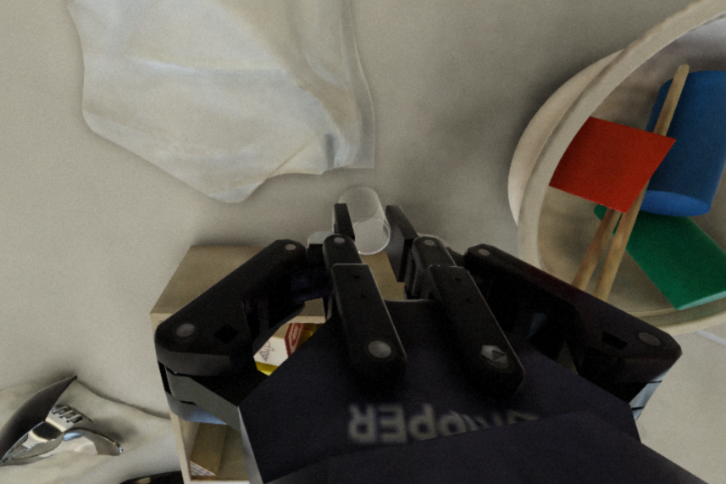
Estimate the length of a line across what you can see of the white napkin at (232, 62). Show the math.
Real span: about 13.2 cm
Opposite edges: (83, 86), (355, 44)
Apparent span = sqrt((355 - 83)^2 + (86 - 44)^2) = 275 px
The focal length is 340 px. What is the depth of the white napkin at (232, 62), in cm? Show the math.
Depth = focal length * real span / apparent span = 340 * 13.2 / 275 = 16.3 cm
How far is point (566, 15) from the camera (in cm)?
15.9
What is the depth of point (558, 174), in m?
0.136
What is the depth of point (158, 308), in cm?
15.2
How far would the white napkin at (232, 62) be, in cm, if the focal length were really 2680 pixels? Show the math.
Depth = focal length * real span / apparent span = 2680 * 13.2 / 275 = 128.6 cm
